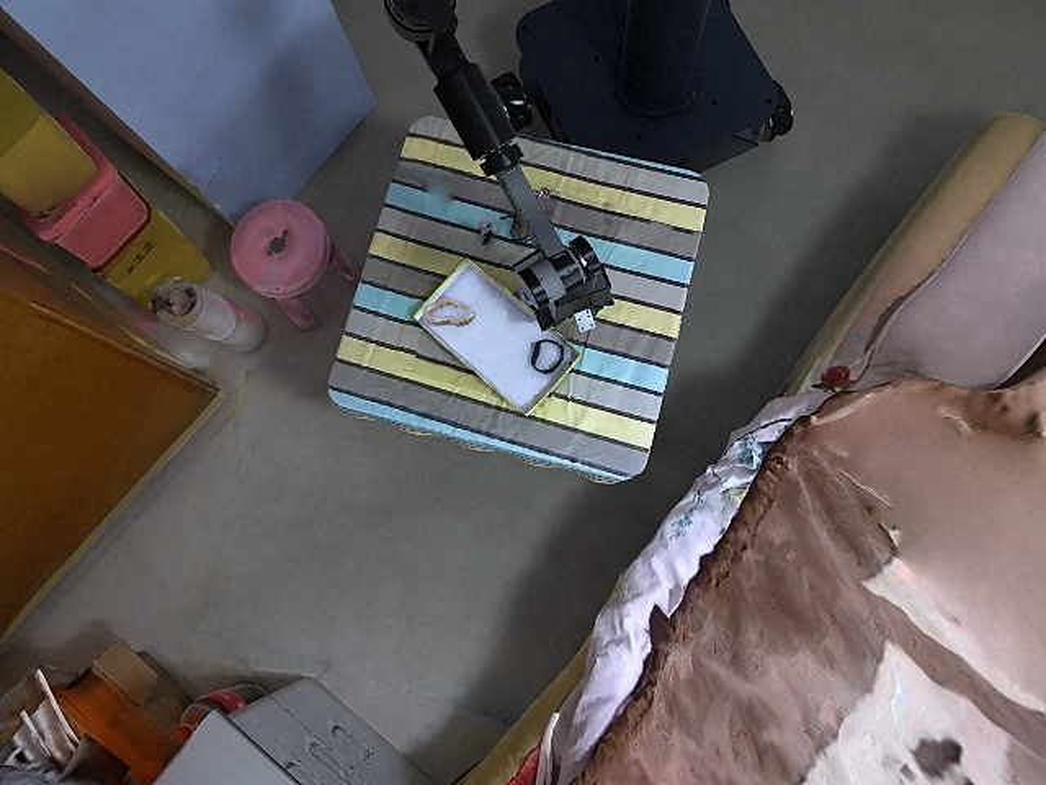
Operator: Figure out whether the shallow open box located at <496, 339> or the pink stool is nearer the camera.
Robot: the shallow open box
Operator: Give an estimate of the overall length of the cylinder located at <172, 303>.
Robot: 0.20 m
